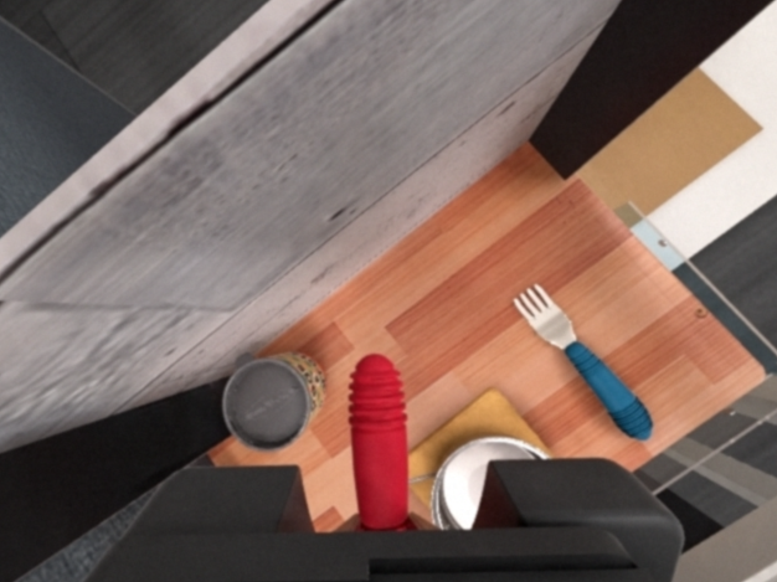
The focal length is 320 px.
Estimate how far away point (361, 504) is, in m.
0.13
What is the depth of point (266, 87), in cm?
7.1
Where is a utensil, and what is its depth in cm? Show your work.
Pixel: (381, 489)
Edges: (351, 442), (407, 442)
Size in the image = 407 - 351 = 56 px
Physical size ~ 2.2 cm
Depth = focal length * physical size / size in the image = 320 * 2.2 / 56 = 12.6 cm
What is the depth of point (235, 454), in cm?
30.1
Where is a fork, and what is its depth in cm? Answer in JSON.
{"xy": [642, 425], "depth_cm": 24.3}
